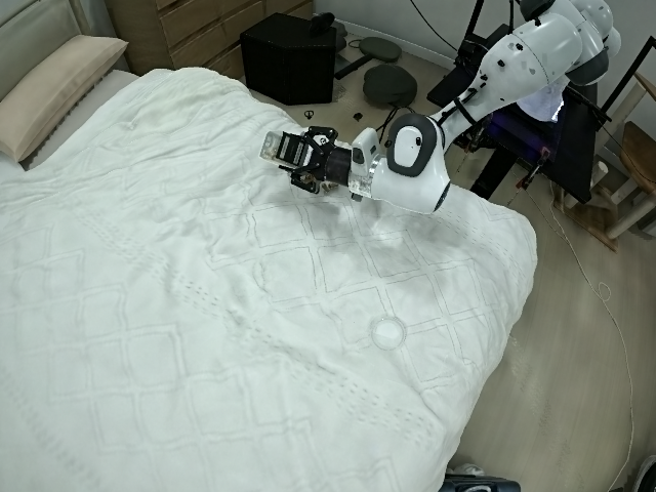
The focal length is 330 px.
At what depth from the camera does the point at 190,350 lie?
0.60m

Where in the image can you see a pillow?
(46,93)

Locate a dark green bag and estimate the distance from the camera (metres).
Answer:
[380,49], 2.162 metres

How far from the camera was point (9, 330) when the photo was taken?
1.787 ft

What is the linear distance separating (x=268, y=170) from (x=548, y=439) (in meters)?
1.63

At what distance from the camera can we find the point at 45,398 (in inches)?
19.40

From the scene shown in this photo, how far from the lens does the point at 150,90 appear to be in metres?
0.89

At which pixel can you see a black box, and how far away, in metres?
(300, 75), 1.736 metres

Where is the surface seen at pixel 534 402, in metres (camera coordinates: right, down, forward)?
(0.951, 0.719, 1.205)

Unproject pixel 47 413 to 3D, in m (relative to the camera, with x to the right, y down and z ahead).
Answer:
(-0.615, 0.367, 0.476)

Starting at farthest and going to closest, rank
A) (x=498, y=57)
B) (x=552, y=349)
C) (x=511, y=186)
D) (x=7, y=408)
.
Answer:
(x=511, y=186)
(x=552, y=349)
(x=7, y=408)
(x=498, y=57)

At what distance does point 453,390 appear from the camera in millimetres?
597

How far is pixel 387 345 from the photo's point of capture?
2.074 feet

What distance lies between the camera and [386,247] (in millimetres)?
751

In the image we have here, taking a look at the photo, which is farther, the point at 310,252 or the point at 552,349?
the point at 552,349

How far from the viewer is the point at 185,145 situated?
2.727 feet

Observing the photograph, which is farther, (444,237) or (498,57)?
(444,237)

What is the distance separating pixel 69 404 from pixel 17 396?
7.10 inches

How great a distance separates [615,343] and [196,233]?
2106mm

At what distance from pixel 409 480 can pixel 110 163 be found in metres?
1.06
